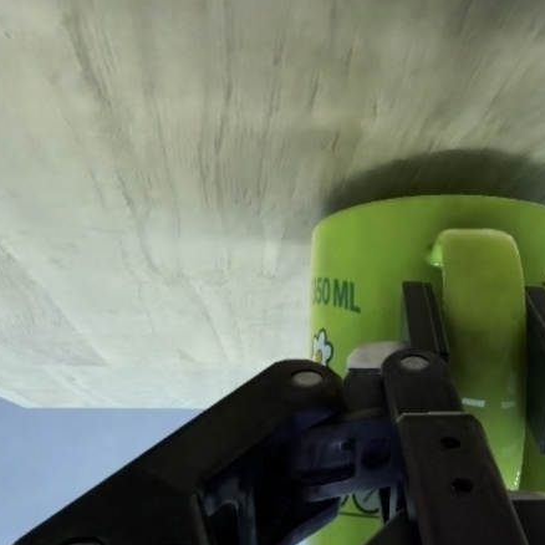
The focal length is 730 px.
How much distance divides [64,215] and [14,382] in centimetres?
39.5

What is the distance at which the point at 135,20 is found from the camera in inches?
5.76

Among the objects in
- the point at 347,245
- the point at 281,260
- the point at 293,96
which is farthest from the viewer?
the point at 281,260

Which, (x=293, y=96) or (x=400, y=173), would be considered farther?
(x=400, y=173)

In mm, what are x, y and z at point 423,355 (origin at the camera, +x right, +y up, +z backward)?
(27, -15, -126)

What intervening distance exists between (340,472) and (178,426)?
1621mm

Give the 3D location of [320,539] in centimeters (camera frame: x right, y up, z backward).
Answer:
(1.3, -7.1, -19.5)

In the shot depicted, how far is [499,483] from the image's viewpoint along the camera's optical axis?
8.6 cm

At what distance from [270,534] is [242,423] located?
0.023 metres

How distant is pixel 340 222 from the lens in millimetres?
208

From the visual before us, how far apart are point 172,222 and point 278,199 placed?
4.2 cm

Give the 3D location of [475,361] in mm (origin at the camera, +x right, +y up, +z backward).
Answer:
(41, -18, -145)

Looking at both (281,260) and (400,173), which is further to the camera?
(281,260)

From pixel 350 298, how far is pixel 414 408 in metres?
0.090

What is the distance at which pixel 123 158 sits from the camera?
20.6cm

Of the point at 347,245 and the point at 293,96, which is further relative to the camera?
the point at 347,245

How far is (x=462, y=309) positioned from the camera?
0.148 m

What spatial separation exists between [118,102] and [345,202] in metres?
0.082

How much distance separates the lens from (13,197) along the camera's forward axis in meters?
0.235

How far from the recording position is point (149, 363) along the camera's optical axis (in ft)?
1.703

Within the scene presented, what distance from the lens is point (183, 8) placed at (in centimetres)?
14.2

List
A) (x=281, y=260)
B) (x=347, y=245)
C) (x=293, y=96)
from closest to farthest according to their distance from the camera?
(x=293, y=96)
(x=347, y=245)
(x=281, y=260)

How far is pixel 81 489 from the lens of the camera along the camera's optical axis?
5.392 feet
